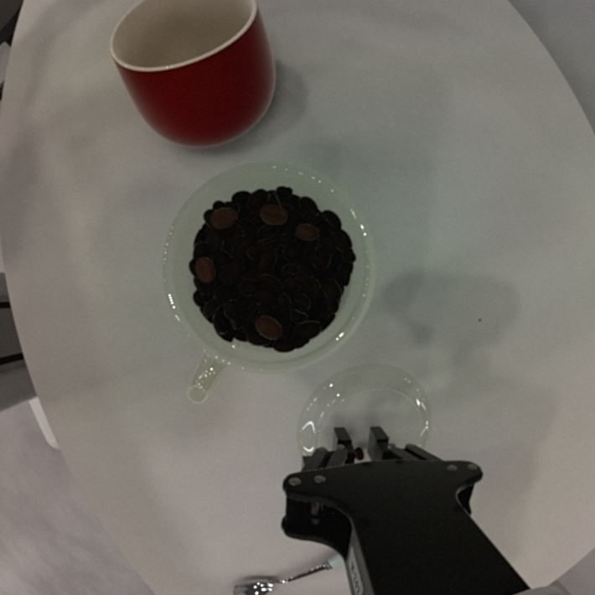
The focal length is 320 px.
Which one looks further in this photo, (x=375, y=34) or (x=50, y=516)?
(x=50, y=516)

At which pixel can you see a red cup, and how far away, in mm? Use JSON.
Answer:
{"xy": [186, 35], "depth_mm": 156}

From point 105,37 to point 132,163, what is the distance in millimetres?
166

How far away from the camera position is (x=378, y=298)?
0.197 m

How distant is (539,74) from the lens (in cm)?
20.5

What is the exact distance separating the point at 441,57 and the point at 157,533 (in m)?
0.467

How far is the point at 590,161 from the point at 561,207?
3.67 inches

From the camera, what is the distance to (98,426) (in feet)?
0.621

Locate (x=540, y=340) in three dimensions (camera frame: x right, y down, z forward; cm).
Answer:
(19.6, 3.3, 20.2)

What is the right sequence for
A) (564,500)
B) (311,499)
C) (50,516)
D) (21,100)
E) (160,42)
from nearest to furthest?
(311,499)
(160,42)
(21,100)
(564,500)
(50,516)

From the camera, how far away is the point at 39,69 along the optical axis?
7.29 inches

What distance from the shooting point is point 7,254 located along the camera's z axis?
18.6 cm

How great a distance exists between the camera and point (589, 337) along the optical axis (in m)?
0.205

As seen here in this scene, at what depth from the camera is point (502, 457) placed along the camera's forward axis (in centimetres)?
20.1

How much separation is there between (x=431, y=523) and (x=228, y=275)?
123 mm

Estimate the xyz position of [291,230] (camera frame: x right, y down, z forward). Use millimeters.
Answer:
(-3, -30, 139)

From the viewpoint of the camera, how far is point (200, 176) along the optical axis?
0.632 ft

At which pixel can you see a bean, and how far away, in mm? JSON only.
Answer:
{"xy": [275, 329], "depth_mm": 128}

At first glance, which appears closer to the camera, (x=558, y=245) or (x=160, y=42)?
(x=160, y=42)
